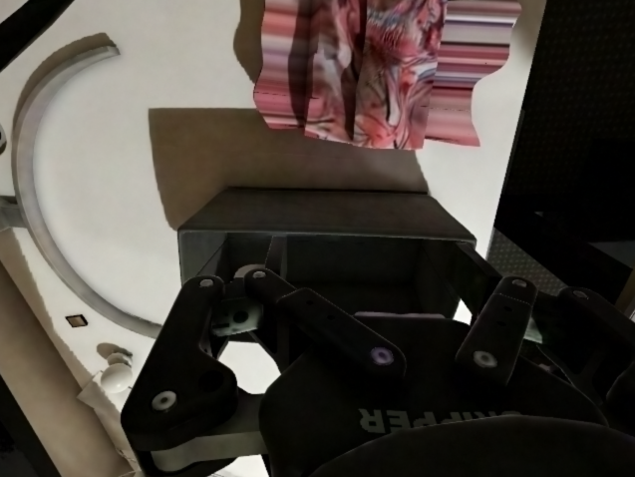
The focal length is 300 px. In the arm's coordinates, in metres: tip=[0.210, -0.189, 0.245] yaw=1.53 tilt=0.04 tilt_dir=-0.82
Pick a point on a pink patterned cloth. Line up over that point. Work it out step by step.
Pink patterned cloth: at (341, 49)
Going straight down, the gripper lands at: (343, 161)
Gap right in the picture ≈ -0.015 m
Gap up in the picture ≈ 0.106 m
Picture right, in the arm's axes = (cos(yaw), sin(yaw)) = (cos(1.53), sin(1.53)) = (0.041, 0.999)
Picture up, in the arm's axes = (-sin(yaw), cos(yaw)) = (-0.999, 0.041)
Move = gap right × picture right + gap up × picture up = -0.015 × (0.041, 0.999) + 0.106 × (-0.999, 0.041) = (-0.107, -0.011) m
New position = tip + move = (0.210, -0.189) + (-0.107, -0.011) = (0.103, -0.200) m
Length of the move = √((-0.107)² + (-0.011)²) = 0.108 m
Already lined up (within 0.02 m)? 0.108 ≥ 0.02, so no
